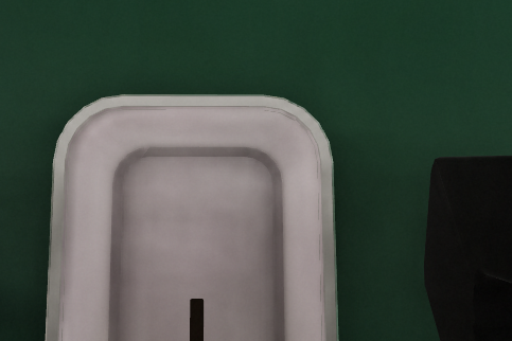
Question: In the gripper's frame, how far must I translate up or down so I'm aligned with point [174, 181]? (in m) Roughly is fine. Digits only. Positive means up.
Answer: -0.01

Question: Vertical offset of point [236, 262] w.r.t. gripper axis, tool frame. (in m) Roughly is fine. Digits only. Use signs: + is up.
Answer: -0.02

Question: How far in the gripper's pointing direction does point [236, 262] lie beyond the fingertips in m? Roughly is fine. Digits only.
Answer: 0.03

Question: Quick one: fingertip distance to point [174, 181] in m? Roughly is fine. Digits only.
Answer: 0.04

